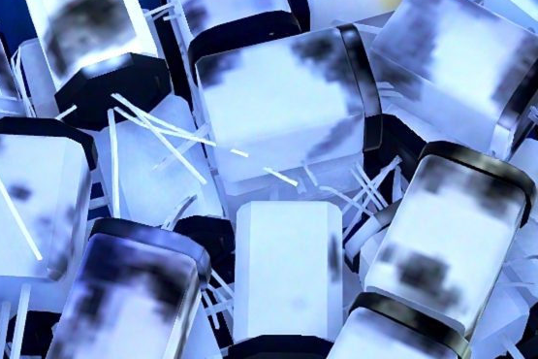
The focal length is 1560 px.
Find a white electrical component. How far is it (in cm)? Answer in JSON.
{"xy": [472, 229], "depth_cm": 36.3}
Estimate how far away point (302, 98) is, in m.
0.382
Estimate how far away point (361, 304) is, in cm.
35.8
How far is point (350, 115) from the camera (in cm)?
38.1
